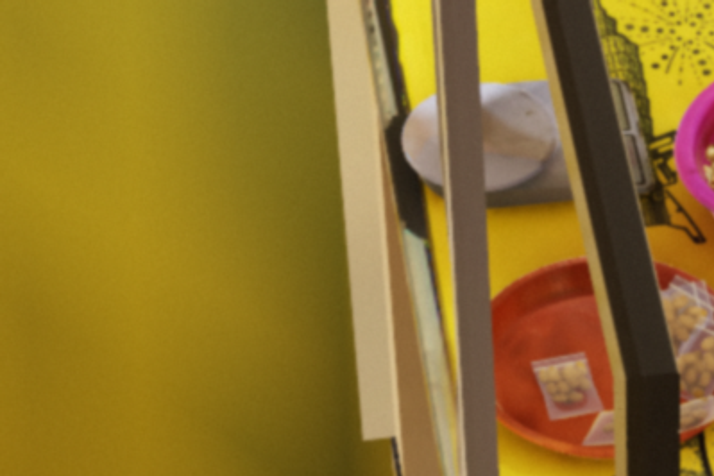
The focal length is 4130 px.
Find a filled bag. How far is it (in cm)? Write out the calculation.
Location: (564, 399)
Edge pixels: (544, 394), (592, 378)
Size in the image = sqrt((592 - 544)^2 + (394 - 378)^2) = 51 px
Physical size: about 4.6 cm
Depth = focal length * physical size / size in the image = 4130 * 4.6 / 51 = 372.5 cm
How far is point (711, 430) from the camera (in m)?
3.695
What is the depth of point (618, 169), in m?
2.041
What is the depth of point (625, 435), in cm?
197.0
